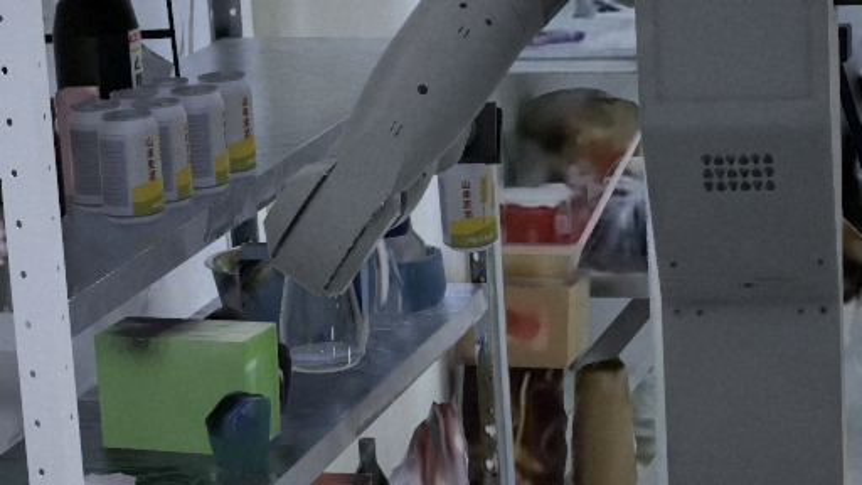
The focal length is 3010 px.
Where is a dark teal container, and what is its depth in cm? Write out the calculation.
Position in the image: (246, 435)
Edges: (235, 471), (240, 390)
Size in the image = √((240 − 235)² + (471 − 390)²) = 81 px
Actual size ≈ 9.5 cm
Distance from the camera = focal length × actual size / size in the image = 3010 × 9.5 / 81 = 353.0 cm
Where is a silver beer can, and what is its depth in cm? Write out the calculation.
Position in the image: (130, 170)
Edges: (126, 109), (135, 223)
Size in the image = √((135 − 126)² + (223 − 109)²) = 114 px
Actual size ≈ 12.8 cm
Distance from the camera = focal length × actual size / size in the image = 3010 × 12.8 / 114 = 338.0 cm
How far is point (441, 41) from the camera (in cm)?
295.9
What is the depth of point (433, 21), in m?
2.978
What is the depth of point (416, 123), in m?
2.913
